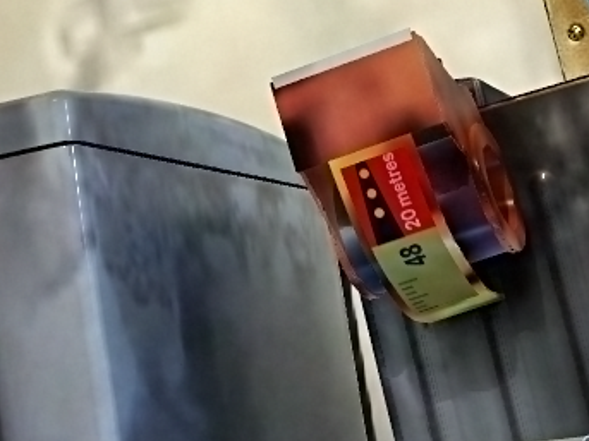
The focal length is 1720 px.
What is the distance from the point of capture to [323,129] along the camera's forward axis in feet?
1.874

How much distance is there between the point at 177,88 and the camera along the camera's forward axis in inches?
37.03

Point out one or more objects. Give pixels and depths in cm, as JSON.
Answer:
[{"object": "orange-red tape dispenser", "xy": [330, 122], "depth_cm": 57.0}]

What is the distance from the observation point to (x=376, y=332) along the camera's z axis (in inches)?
24.97

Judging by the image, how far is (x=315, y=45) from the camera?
0.915m

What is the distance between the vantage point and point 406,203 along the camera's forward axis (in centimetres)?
56.6

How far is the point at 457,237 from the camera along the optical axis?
0.583m

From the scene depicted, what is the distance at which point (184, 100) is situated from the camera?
36.96 inches

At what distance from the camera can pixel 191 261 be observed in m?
0.703
